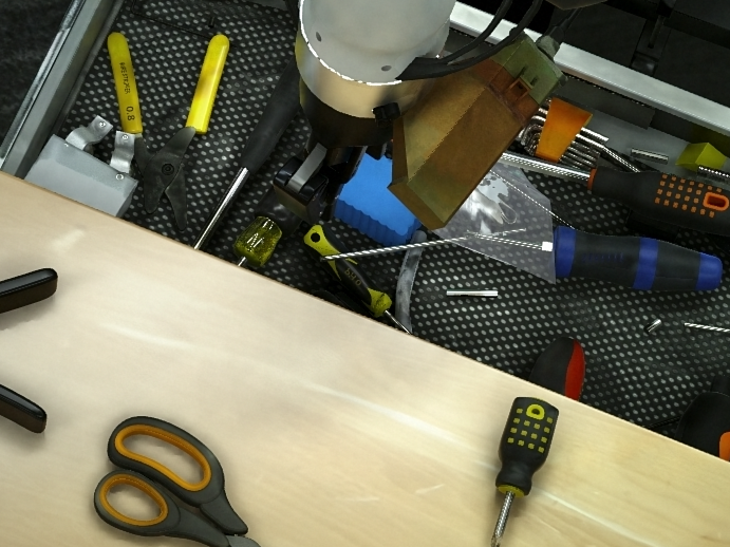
1. I'd like the distance from the camera to the yellow handled pliers located at (166, 174). [metres] Round it.
about 2.1m
2. The spot at pixel (595, 13): more than 1m from the lens or not? Return a boolean.
true
3. What's the z-distance of the spot at pixel (354, 59) from the camera? [metres] Round it.
about 1.8m
4. Depth to the spot at pixel (640, 203), please. [metres] Round it.
about 2.1m
5. How far is the yellow handled pliers located at (166, 174) away from the spot at pixel (354, 59)? [metres] Round it.
about 0.4m
6. The spot at pixel (92, 300) — depth? [metres] Round it.
about 1.9m
7. depth of the spot at pixel (156, 132)
[metres] Round it.
about 2.1m
